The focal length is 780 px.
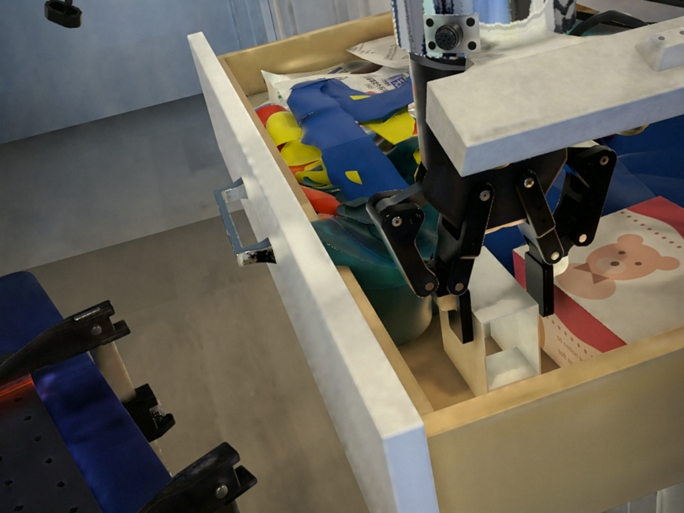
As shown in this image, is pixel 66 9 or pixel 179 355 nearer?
pixel 66 9

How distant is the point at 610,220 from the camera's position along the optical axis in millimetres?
530

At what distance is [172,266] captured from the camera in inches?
87.33

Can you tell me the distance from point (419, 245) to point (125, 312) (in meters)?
1.63

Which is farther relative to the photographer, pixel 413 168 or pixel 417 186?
pixel 413 168

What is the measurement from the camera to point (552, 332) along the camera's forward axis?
0.51 metres

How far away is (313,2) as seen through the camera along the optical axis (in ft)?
5.47

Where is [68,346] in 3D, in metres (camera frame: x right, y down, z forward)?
(-0.196, 0.064, 0.560)

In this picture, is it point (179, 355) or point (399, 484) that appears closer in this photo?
point (399, 484)

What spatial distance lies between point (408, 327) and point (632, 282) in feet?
0.50

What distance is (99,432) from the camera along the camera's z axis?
1.690ft

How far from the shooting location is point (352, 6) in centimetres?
127.9

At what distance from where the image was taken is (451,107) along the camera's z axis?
30.6cm

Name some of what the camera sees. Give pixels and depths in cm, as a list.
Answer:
- blue plastic material (350, 142): 67.9 cm

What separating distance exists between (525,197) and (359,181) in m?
0.23

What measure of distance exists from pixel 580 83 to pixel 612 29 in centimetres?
67.2

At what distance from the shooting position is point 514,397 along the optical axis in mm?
381

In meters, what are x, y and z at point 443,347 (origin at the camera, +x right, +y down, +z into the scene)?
(0.071, 0.063, 0.548)
